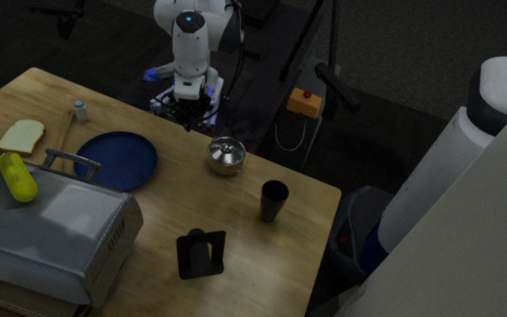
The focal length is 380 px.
- Which has the larger distance to the camera, the yellow corn or the white salt shaker at (81,111)?
A: the yellow corn
B: the white salt shaker
- B
- What is the width of the black bookend?
A: 18.1 cm
B: 8.2 cm
C: 12.2 cm
- C
- Can you tell whether the silver lid is broader than 5 cm?
A: No
B: Yes
- B
- Looking at this photo, what's the depth of the silver lid?
A: 77.7 cm
B: 118.5 cm
- B
- Teleop here, how wide is the black cup so I can set the jaws?
A: 14.9 cm
B: 6.8 cm
- B
